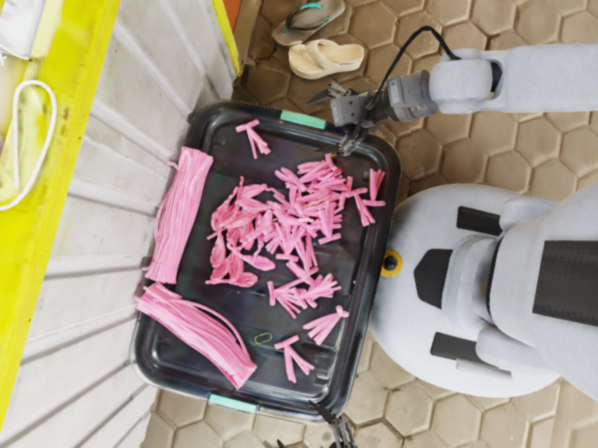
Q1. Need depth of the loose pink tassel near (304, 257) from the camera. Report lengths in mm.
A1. about 992 millimeters

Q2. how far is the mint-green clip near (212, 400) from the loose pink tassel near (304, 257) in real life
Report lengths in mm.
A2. about 373 millimeters

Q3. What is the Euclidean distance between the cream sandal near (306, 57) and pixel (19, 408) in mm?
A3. about 1222 millimeters

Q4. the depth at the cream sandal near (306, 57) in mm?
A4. about 1445 millimeters

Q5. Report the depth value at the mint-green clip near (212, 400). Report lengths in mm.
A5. about 983 millimeters

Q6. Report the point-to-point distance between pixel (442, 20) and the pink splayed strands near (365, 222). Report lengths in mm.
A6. about 887 millimeters

